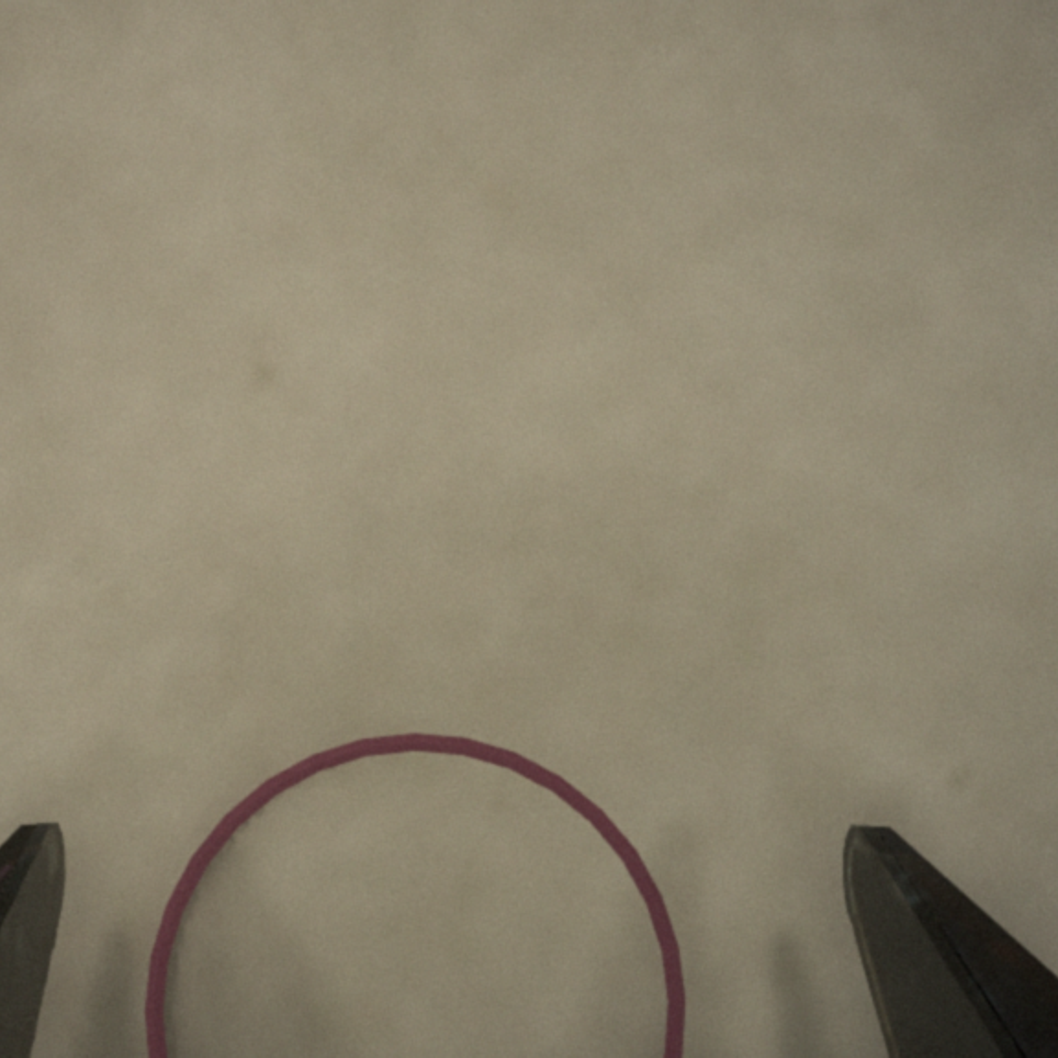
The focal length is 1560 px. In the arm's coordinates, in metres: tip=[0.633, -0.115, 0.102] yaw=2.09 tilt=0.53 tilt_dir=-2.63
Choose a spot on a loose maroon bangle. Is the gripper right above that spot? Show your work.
Loose maroon bangle: at (232, 820)
Going straight down, the gripper lands at: (442, 794)
Error right in the picture ≈ -0.021 m
Error up in the picture ≈ -0.002 m
Picture right, in the arm's axes = (cos(yaw), sin(yaw)) = (cos(2.09), sin(2.09)) = (-0.496, 0.868)
Picture up, in the arm's axes = (-sin(yaw), cos(yaw)) = (-0.868, -0.496)
Move = error right * picture right + error up * picture up = -0.021 * (-0.496, 0.868) + (-0.002) * (-0.868, -0.496) = (0.012, -0.017) m
Target = tip + move = (0.633, -0.115) + (0.012, -0.017) = (0.645, -0.132) m
Distance to move = sqrt(0.012^2 + (-0.017)^2) = 0.021 m
Lined up (within 0.02 m)? 0.021 >= 0.02, so no
